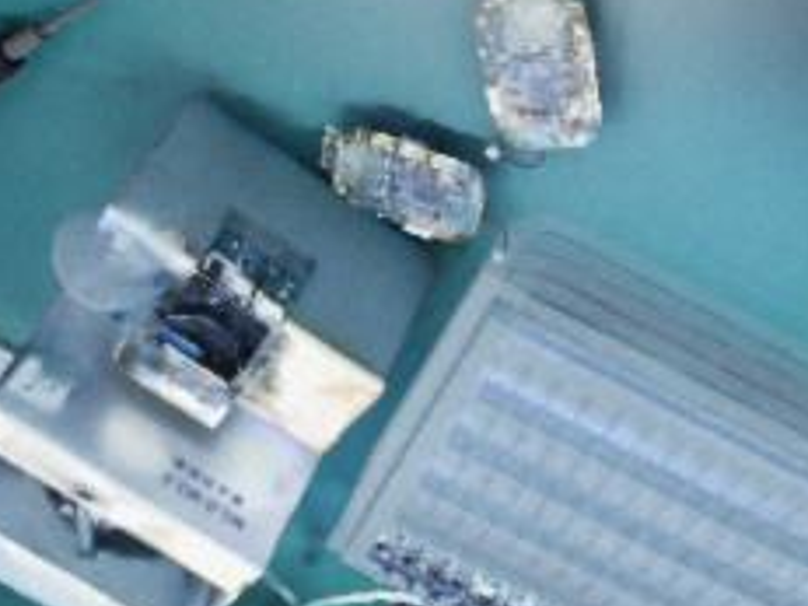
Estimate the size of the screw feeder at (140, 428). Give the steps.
True span ≈ 22.7 cm
Edge pixels: (29, 598), (310, 171)
Span in the image = sqrt((310 - 29)^2 + (598 - 171)^2) = 511 px
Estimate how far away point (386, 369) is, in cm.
48.2
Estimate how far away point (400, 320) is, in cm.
49.7
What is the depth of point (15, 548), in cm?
53.5
